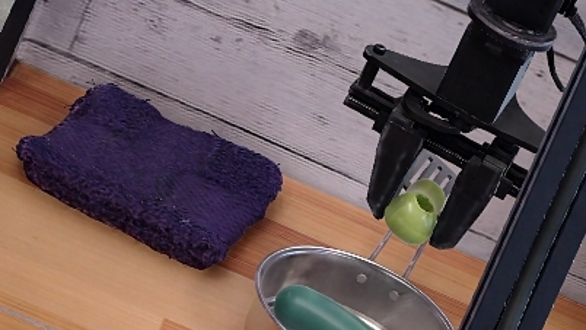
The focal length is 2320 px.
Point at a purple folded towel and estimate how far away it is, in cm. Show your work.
Pixel: (178, 218)
Edge pixels: (54, 125), (253, 225)
Span in pixels = √((253 − 54)² + (225 − 125)²) = 223 px
Physical span ≈ 10.4 cm
Depth = focal length × physical span / span in pixels = 2320 × 10.4 / 223 = 108.2 cm
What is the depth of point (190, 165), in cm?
111.0
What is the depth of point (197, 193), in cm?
109.1
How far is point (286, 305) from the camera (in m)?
1.032
